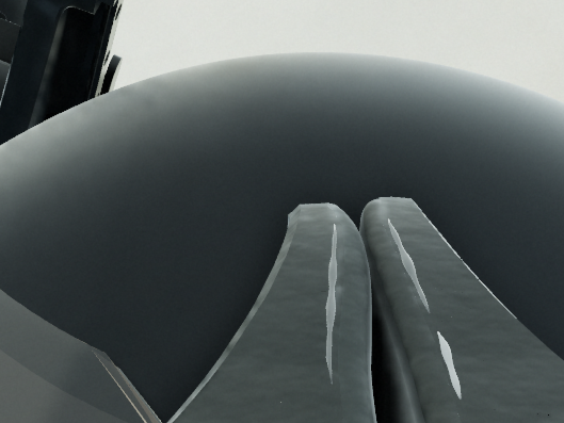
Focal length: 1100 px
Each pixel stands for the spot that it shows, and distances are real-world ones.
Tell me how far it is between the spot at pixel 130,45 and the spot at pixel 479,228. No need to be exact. 0.45 m
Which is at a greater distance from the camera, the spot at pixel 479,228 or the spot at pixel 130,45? the spot at pixel 130,45
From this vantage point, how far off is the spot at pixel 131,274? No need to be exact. 0.13 m
